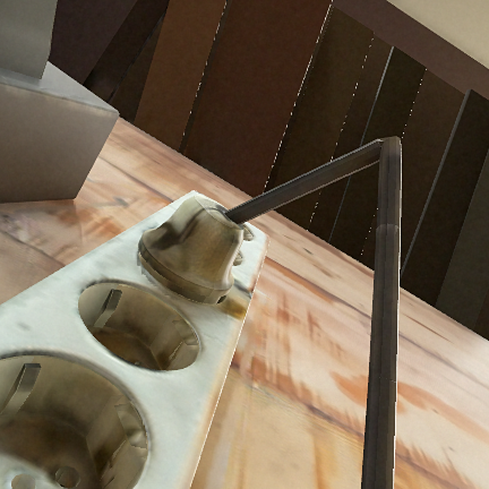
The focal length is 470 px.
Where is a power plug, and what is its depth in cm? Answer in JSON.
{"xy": [180, 263], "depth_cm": 16.3}
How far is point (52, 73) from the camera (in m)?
0.27
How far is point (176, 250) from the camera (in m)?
0.16
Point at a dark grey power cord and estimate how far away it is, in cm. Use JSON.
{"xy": [379, 409], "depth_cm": 10.4}
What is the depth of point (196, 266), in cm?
16.3
